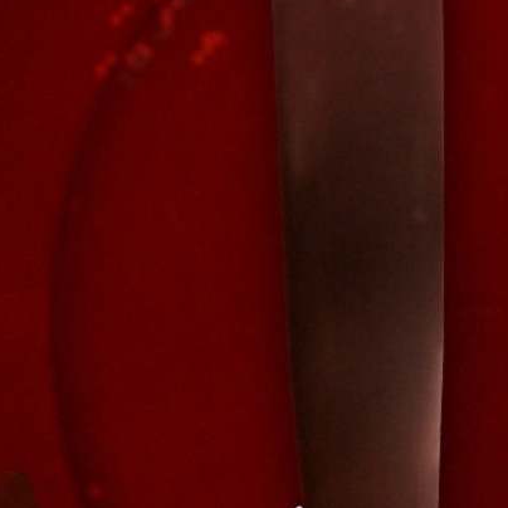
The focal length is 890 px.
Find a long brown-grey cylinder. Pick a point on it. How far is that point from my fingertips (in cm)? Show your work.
Where the fingertips would meet: at (346, 498), depth ≈ 9.2 cm
Long brown-grey cylinder: at (353, 492), depth ≈ 14.9 cm
Forward = object depth - fingertip depth = 14.9 - 9.2 = 5.7 cm
Right of the fingertips ≈ 0.2 cm
Down from the fingertips ≈ 1.9 cm
Distance = √(forward² + right² + down²) = √(5.7² + 0.2² + 1.9²) = 6.0 cm
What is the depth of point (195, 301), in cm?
18.0
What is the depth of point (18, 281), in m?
0.174
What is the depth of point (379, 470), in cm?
14.8
